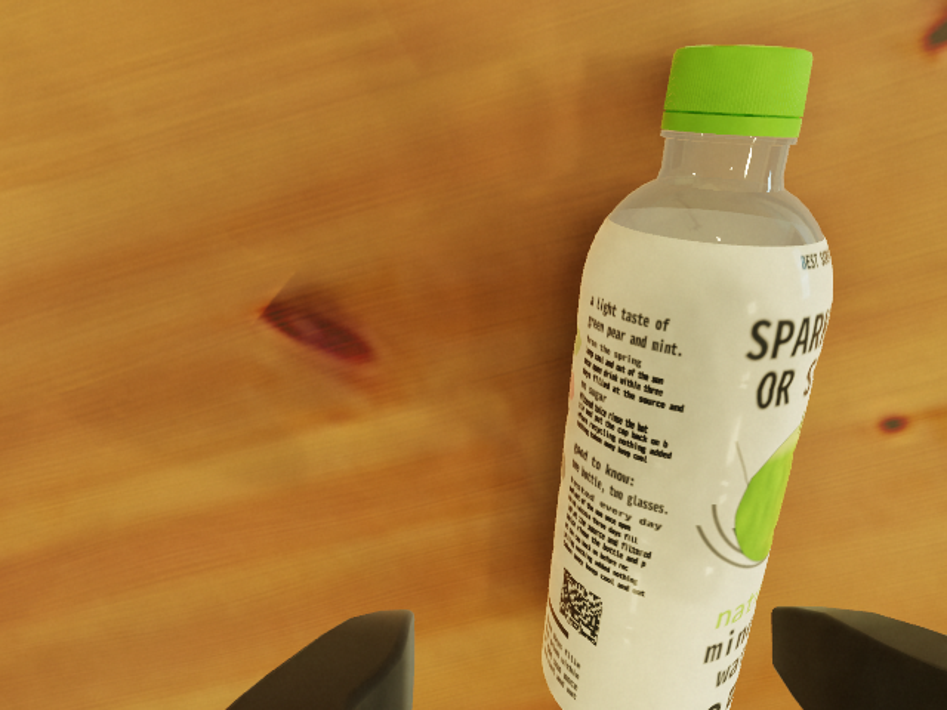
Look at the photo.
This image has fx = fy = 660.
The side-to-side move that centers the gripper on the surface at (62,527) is 17 centimetres left.
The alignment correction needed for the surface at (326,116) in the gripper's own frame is 7 centimetres left and 13 centimetres up.
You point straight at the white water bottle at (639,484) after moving 1 centimetre right and 3 centimetres up.
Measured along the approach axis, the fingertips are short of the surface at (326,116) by 3 centimetres.
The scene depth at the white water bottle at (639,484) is 16 centimetres.
